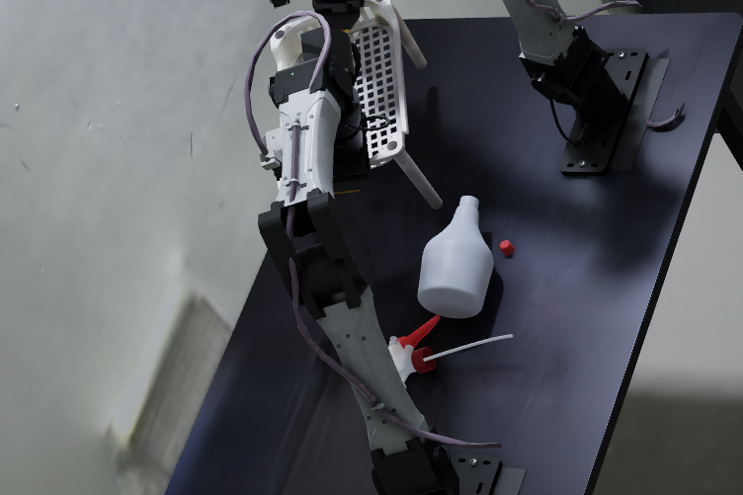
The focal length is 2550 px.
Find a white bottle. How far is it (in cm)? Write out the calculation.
Pixel: (459, 249)
Edges: (450, 318), (465, 195)
Apparent span = √((465 − 450)² + (318 − 195)²) = 124 px
Actual span ≈ 16.2 cm
Distance = focal length × actual span / apparent span = 2550 × 16.2 / 124 = 333.1 cm
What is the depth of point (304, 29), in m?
3.452
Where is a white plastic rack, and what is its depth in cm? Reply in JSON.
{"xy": [388, 15], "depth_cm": 338.9}
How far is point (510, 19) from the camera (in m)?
3.535
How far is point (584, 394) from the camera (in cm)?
309.1
